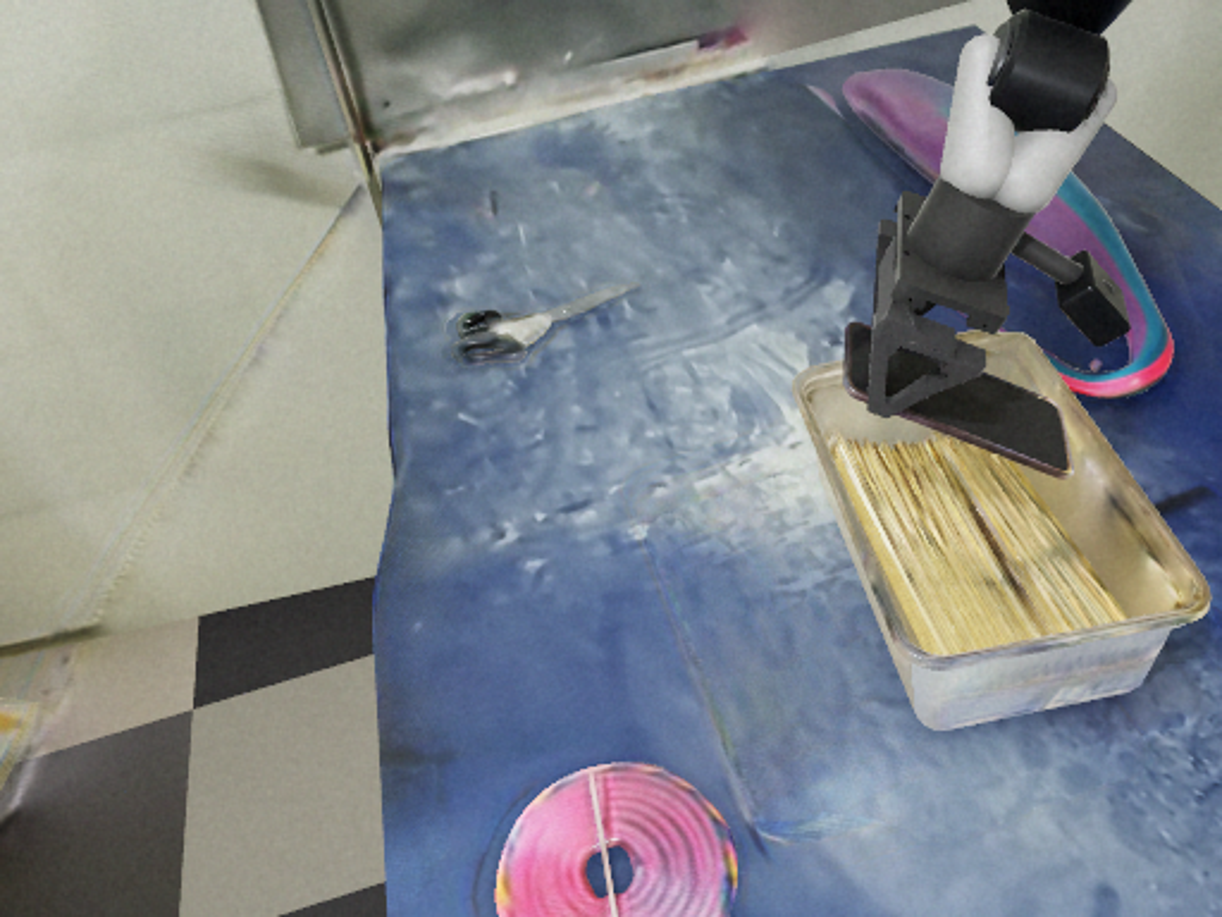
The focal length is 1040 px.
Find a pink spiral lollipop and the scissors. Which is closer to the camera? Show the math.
Pink spiral lollipop: pixel (552, 884), depth ≈ 64.3 cm
Scissors: pixel (511, 345), depth ≈ 105.9 cm
Comparison: 64.3 < 105.9
Closer to the camera: pink spiral lollipop
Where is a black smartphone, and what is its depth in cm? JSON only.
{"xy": [982, 404], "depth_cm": 68.5}
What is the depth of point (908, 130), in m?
1.176
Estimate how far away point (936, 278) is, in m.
0.585
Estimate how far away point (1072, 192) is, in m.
1.001
